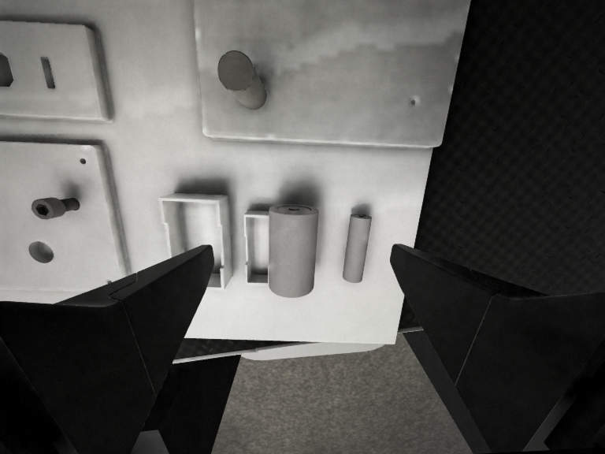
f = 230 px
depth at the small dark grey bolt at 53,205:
14 cm.
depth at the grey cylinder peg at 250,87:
10 cm.
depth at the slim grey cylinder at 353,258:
16 cm.
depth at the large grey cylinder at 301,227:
14 cm.
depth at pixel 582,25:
14 cm.
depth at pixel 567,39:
14 cm.
